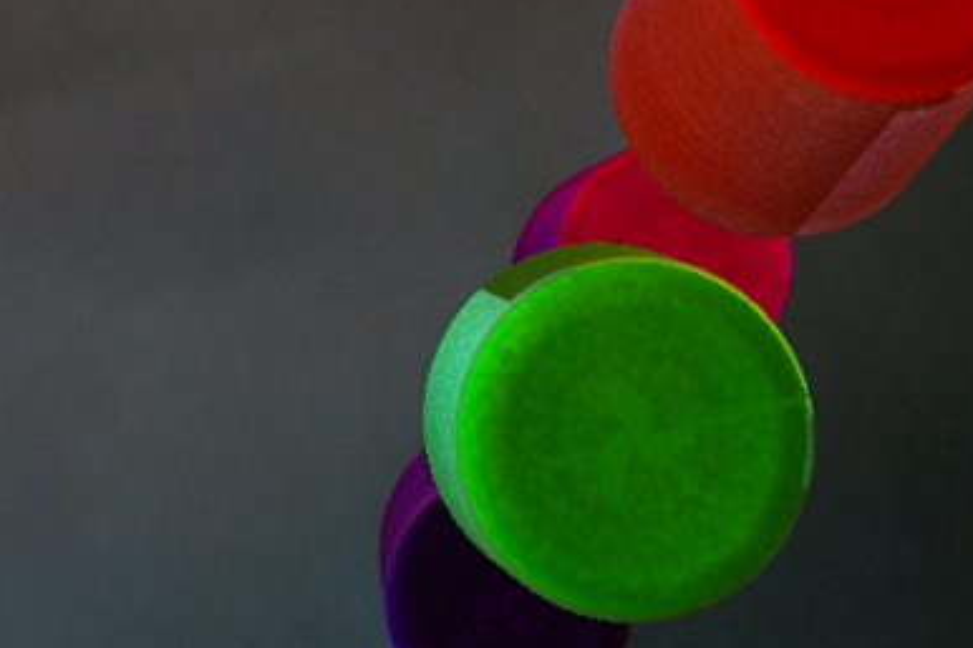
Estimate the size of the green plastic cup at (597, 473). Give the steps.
Physical size ≈ 5.3 cm
Edge pixels: (537, 594), (700, 268)
Apparent size = √((700 − 537)² + (594 − 268)²) = 364 px
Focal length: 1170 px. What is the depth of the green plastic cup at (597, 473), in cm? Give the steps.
Depth = focal length × physical size ÷ apparent size = 1170 × 5.3 ÷ 364 = 17.0 cm
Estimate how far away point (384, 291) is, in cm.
34.0
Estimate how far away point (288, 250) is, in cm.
34.1
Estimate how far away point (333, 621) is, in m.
0.328
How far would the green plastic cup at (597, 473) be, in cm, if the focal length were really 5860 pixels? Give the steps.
Depth = focal length × physical size ÷ apparent size = 5860 × 5.3 ÷ 364 = 85.3 cm
